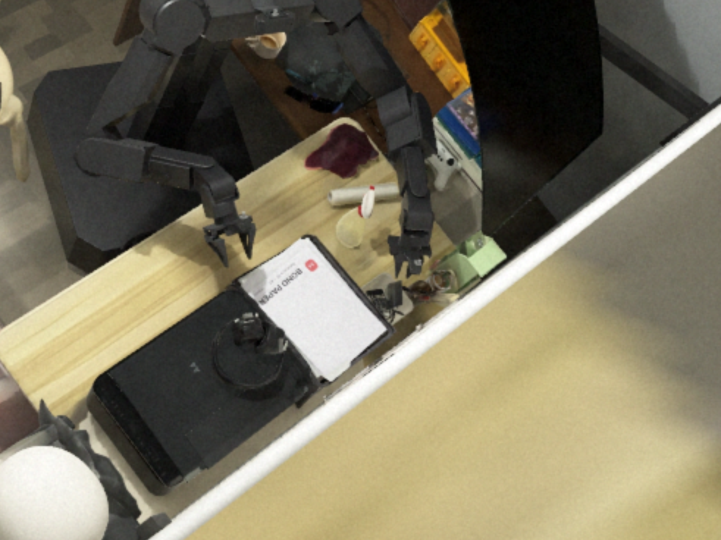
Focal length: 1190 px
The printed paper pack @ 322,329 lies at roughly 2.89 m from the camera.
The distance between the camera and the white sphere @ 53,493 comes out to 2.24 m.
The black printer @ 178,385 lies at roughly 2.73 m from the camera.
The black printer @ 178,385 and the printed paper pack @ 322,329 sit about 0.39 m from each other.
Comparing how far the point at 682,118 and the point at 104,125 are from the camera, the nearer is the point at 104,125.
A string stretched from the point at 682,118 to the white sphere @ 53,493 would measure 2.35 m.
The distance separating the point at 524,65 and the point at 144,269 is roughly 1.10 m.
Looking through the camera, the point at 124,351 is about 2.87 m away.
